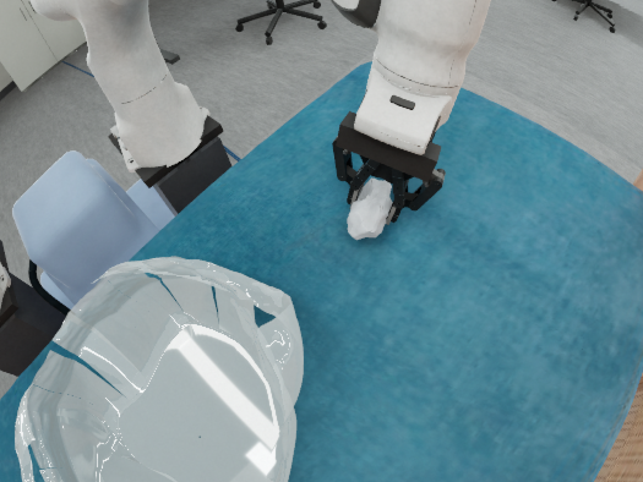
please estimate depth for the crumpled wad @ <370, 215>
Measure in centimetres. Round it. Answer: 45 cm
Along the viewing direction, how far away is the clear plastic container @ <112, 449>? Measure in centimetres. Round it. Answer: 35 cm
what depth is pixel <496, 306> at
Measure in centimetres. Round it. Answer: 42 cm
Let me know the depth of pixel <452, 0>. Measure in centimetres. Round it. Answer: 22 cm
